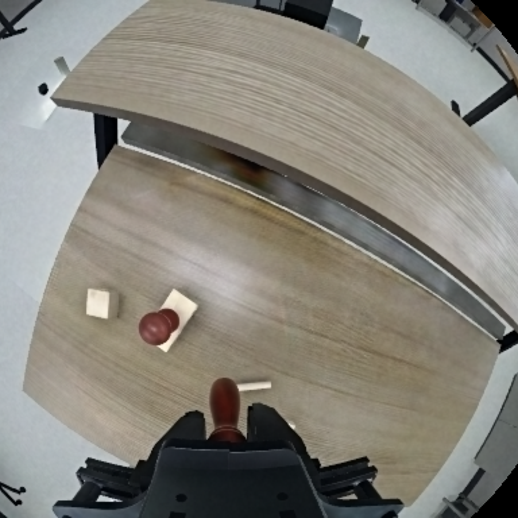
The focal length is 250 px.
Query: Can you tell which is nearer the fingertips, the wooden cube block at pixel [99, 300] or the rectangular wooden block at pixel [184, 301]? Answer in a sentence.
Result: The rectangular wooden block is nearest.
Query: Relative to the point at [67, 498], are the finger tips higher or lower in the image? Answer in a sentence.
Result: The finger tips are higher in the image.
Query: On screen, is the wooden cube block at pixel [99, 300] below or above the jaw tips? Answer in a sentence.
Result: The wooden cube block at pixel [99, 300] appears above the jaw tips in the photo.
